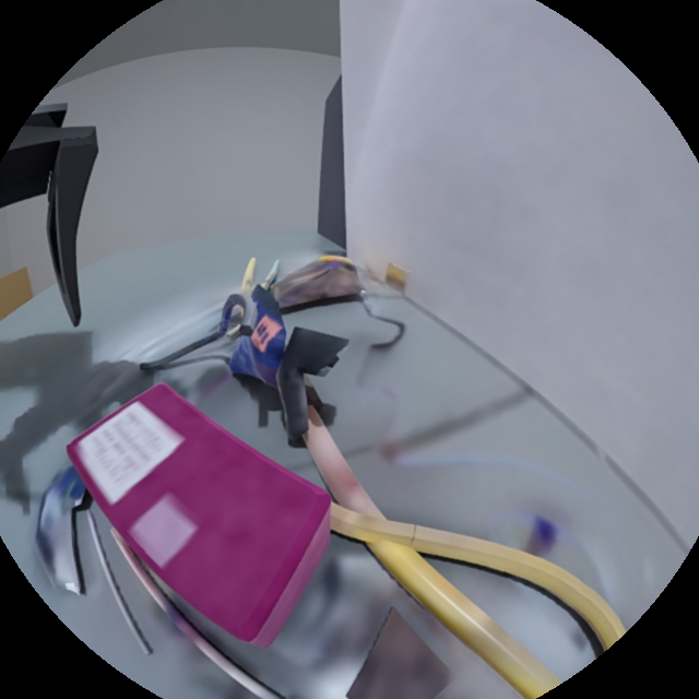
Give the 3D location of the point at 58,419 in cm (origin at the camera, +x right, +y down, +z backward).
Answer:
(-19.5, 4.7, -10.3)

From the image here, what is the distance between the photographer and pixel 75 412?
0.11m

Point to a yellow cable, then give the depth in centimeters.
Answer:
(433,593), 5.9 centimeters

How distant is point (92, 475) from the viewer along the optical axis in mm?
54

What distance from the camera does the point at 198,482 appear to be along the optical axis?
64mm

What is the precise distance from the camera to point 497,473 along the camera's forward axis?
0.369ft

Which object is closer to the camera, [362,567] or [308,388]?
[362,567]

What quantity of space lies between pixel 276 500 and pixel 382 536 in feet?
0.13

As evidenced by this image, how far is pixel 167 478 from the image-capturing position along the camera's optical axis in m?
0.06

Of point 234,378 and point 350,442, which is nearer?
point 350,442

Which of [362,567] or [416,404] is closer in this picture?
[362,567]

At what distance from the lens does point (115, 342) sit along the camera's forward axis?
0.643 ft

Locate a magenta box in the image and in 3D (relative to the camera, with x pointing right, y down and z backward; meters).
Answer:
(252,535), at (-0.024, 0.045, -0.053)

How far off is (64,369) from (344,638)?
0.28 meters

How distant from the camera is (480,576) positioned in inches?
2.69

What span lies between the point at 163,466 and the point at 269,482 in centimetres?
3.6

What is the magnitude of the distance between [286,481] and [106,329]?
0.30 meters

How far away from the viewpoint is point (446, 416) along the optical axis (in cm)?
15.0

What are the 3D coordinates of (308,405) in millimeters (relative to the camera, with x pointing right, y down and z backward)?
(-21, 29, -138)

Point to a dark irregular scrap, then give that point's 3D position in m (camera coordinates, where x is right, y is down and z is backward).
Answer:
(317, 356), at (-0.012, 0.003, -0.105)
